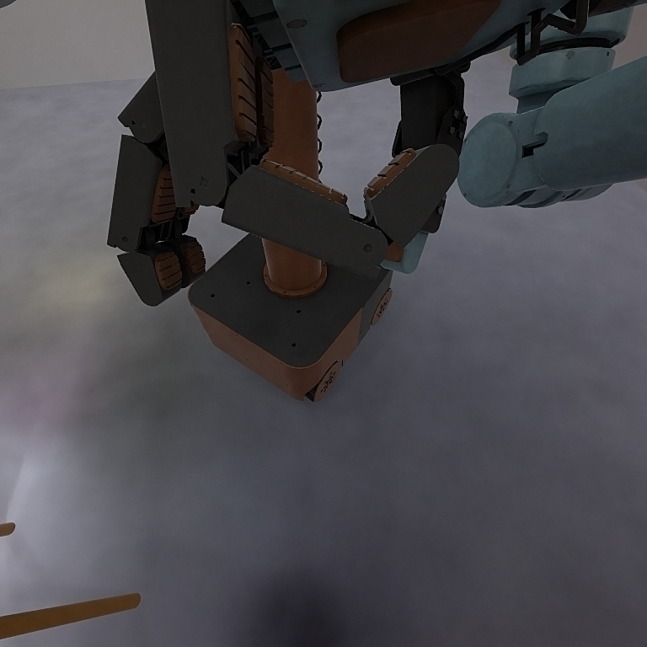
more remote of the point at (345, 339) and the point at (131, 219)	the point at (345, 339)
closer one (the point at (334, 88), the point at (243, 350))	the point at (334, 88)
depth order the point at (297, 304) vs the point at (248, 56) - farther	the point at (297, 304)
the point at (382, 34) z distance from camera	98 mm
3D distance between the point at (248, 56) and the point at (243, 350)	968 mm
